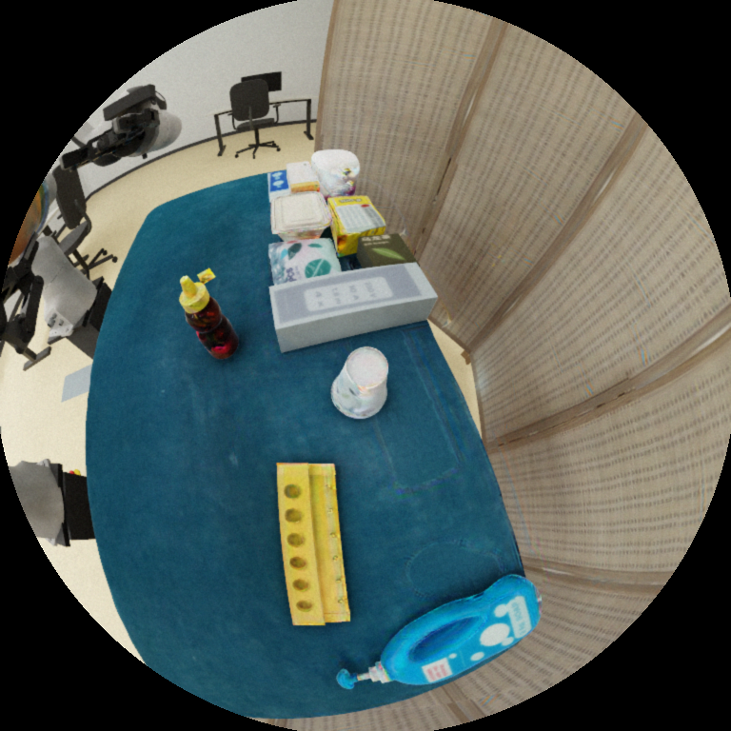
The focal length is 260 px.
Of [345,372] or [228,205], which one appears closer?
[345,372]

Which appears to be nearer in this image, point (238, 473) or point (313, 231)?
point (238, 473)

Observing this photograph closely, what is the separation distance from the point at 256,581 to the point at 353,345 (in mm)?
376

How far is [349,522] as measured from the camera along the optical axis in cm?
28.5

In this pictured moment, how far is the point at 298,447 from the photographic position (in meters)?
0.32

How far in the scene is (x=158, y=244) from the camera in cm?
47.9

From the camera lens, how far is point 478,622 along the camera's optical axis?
0.591 feet

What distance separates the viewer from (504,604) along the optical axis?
0.19 meters

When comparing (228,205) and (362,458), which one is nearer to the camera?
(362,458)

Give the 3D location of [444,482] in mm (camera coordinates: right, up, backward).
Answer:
(110, -162, -319)

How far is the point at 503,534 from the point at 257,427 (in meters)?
0.39

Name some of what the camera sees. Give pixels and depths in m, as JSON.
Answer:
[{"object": "yellow package", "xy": [345, 232], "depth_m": 0.432}, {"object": "dark sauce bottle", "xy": [214, 324], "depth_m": 0.295}, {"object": "blue pump bottle", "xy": [419, 647], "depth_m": 0.173}, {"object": "white box", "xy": [297, 315], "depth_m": 0.337}, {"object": "white cup", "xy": [361, 365], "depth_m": 0.289}, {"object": "rectangular food container", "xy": [288, 214], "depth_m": 0.460}]

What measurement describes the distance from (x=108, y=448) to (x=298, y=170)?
0.79 metres

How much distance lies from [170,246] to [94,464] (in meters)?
0.53

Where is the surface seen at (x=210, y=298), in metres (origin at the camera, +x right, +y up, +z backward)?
(-0.203, 0.088, -0.287)

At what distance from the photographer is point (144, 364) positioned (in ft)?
1.11

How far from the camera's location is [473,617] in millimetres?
190

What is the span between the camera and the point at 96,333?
39.9 centimetres
